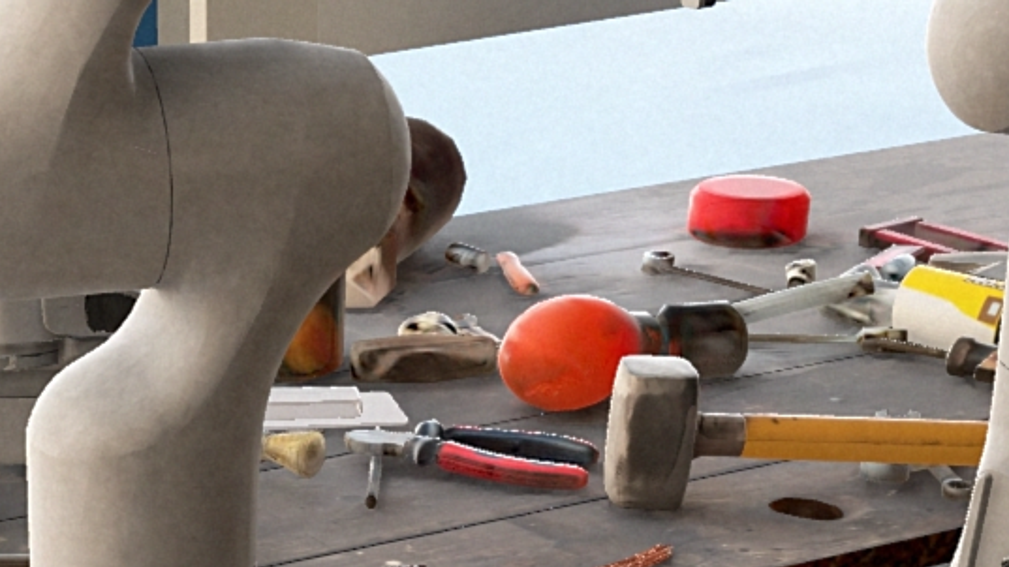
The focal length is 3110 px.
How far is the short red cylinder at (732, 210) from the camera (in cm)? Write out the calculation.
Real size ~ 9.7 cm
Endpoints: (689, 207), (807, 217)
Apparent size = sqrt((807 - 689)**2 + (217 - 207)**2) = 118 px
Distance = focal length * real size / apparent size = 3110 * 9.7 / 118 = 255.7 cm
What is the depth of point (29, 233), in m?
1.373
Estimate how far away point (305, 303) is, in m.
1.436
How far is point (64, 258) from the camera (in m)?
1.387
